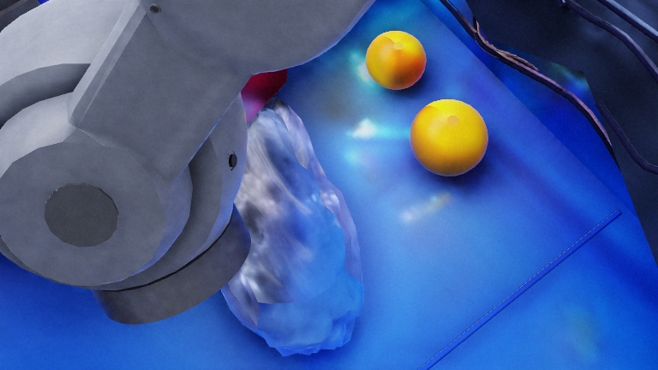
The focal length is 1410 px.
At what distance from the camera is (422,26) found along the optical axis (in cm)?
95.2

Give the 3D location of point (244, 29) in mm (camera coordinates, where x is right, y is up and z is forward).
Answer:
(-23, 43, 389)

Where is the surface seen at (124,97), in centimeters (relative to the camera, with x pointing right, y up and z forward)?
(-5.9, 2.5, 40.5)

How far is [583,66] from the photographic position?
0.849 meters

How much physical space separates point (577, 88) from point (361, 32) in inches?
5.99

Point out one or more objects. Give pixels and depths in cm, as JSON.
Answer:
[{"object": "orange", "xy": [449, 132], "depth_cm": 87.6}, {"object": "yellow fruit", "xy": [403, 61], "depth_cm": 91.0}]

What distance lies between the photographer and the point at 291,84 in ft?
3.049

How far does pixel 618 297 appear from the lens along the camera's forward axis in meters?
0.874

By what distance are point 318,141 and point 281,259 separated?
0.115 m

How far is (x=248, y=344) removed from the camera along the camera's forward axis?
850 millimetres

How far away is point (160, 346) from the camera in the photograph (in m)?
0.847

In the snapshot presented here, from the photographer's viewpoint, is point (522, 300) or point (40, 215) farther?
point (522, 300)

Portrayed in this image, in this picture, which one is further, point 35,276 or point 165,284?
point 35,276

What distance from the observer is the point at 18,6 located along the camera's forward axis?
1.604 ft

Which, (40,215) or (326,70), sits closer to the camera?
(40,215)

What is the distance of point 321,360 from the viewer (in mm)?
848

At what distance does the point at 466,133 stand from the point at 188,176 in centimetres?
46.3

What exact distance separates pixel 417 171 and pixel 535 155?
7.8 cm
